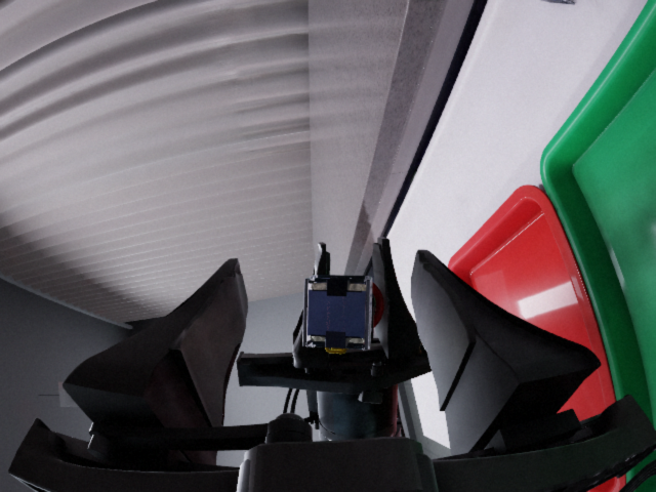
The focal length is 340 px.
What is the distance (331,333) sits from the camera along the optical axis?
0.465 feet

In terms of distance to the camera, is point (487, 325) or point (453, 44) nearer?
point (487, 325)

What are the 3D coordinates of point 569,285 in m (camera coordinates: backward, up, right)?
(-0.262, -0.037, 0.227)

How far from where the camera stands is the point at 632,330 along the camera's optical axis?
18.3cm

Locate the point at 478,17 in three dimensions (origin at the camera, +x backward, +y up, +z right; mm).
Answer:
(-320, 277, 183)

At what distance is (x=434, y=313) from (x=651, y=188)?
0.209m

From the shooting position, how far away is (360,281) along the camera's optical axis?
0.152m

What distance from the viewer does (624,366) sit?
0.178m

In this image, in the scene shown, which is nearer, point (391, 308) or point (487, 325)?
point (487, 325)

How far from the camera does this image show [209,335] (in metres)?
0.086

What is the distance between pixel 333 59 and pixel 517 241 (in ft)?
1.756

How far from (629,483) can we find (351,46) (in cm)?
60.2

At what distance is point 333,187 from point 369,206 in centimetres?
32.8

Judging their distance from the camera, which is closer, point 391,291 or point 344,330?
point 344,330

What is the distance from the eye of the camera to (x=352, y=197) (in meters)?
0.748

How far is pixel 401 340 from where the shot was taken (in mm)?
197

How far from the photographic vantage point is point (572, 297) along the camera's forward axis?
25.9cm

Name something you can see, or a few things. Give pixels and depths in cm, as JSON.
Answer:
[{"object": "red button", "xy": [350, 297], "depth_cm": 14.3}]
